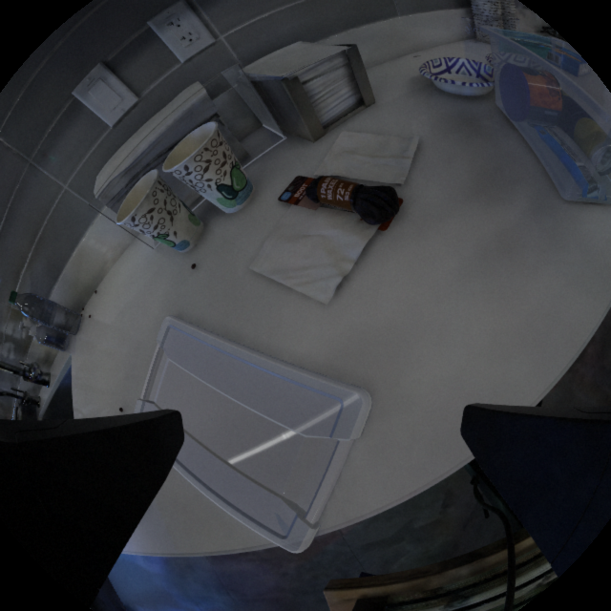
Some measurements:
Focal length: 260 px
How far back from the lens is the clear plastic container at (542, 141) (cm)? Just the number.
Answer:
15.6
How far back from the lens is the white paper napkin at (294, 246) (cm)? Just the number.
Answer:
26.5
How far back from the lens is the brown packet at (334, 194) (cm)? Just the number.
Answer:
24.2
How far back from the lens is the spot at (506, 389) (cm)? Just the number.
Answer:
14.6
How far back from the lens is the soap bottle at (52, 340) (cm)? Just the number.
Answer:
44.5
